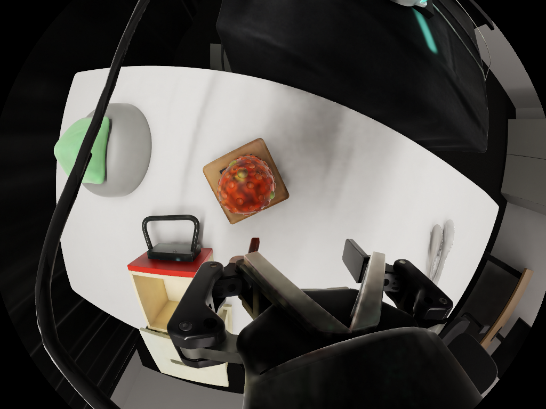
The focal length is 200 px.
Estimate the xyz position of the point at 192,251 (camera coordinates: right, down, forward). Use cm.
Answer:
(-11.4, 6.7, 25.9)

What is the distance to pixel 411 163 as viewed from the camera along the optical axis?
0.289 metres

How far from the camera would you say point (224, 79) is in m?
0.249

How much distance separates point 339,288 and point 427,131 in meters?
0.365

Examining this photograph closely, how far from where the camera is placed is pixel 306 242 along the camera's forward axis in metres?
0.313

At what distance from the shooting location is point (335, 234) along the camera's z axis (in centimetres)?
31.2

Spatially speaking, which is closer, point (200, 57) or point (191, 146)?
point (191, 146)

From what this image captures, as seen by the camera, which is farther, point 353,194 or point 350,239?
point 353,194

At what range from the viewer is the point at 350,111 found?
0.876ft

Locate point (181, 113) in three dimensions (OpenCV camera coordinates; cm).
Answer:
(-14.1, -14.0, 25.7)

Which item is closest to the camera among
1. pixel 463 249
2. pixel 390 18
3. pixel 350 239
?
pixel 350 239

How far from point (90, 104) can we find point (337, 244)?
1.795ft

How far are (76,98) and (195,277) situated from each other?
482 millimetres

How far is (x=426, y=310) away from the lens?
0.218 feet

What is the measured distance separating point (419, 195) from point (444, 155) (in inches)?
49.70

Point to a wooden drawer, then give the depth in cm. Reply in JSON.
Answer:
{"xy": [179, 266], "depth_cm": 23.5}

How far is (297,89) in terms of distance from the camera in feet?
0.844

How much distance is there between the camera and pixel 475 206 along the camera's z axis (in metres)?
0.319
